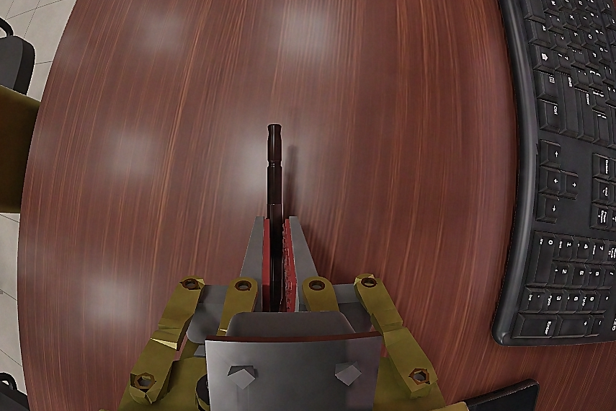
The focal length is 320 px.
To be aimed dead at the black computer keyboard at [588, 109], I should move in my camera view up.
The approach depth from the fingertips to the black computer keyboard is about 0.006 metres.
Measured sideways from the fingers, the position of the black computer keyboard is 0.240 metres to the right.
